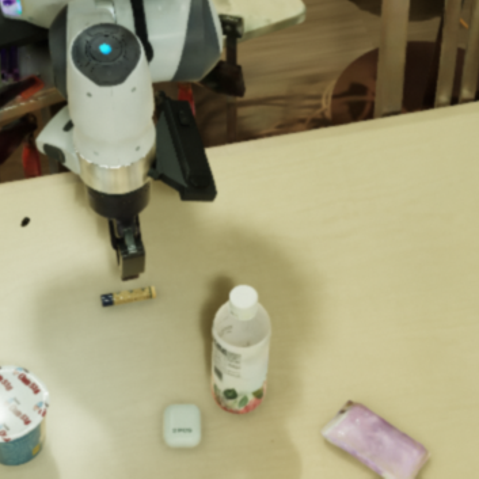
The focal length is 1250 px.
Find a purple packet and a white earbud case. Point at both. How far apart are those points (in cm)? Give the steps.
Purple packet: at (372, 452), depth ≈ 144.2 cm
White earbud case: at (178, 421), depth ≈ 145.9 cm
Difference across the image ≈ 22.6 cm
Depth difference = 145.9 - 144.2 = 1.7 cm
Straight-line distance = sqrt(difference across the image^2 + depth difference^2) = sqrt(22.6^2 + 1.7^2) = 22.7 cm
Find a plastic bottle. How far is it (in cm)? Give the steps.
Pixel: (242, 394)
Edge pixels: (212, 357), (268, 357)
Span in the image = 268 - 212 = 56 px
Actual span ≈ 6.4 cm
Distance from the camera = focal length * actual span / span in the image = 1250 * 6.4 / 56 = 142.9 cm
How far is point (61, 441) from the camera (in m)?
1.46
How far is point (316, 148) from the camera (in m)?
1.75
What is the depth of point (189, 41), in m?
1.31
